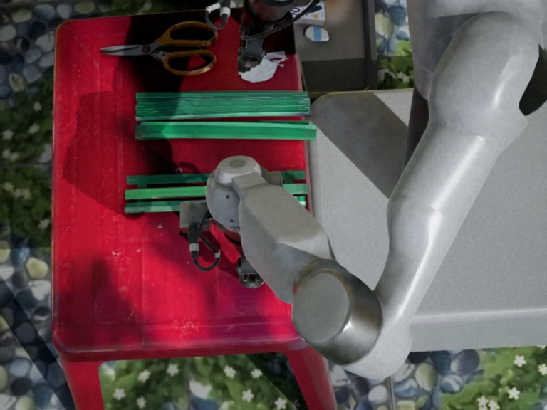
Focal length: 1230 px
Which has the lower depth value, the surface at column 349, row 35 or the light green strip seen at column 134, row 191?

the light green strip seen at column 134, row 191

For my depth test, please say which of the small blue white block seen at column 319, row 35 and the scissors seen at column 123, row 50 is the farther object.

the small blue white block

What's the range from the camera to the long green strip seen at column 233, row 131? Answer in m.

2.11 meters

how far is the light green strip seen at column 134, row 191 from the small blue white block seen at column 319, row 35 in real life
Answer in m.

0.83 meters

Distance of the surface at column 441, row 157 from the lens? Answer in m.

1.38 meters

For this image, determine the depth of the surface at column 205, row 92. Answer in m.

2.14 meters

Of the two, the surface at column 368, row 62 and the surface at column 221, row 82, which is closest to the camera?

the surface at column 221, row 82

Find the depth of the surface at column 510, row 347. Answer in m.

2.46 meters

